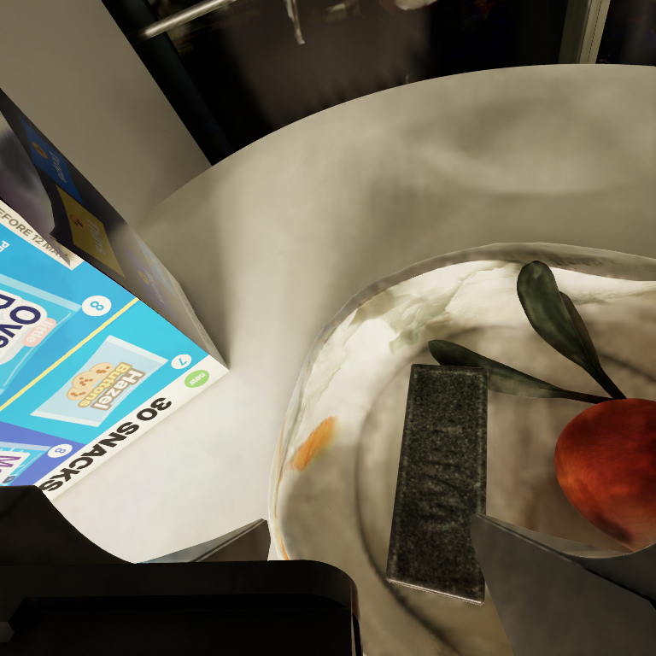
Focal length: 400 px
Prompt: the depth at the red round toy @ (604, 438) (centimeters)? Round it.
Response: about 19 centimeters

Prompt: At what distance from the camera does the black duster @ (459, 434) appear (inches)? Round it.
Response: about 9 inches

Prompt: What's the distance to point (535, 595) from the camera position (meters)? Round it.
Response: about 0.10 meters

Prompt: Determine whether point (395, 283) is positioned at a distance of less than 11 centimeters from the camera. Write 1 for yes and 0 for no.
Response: 0

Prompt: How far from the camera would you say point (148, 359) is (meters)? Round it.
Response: about 0.31 meters

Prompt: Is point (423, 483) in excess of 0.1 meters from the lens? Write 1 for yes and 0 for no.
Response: 1

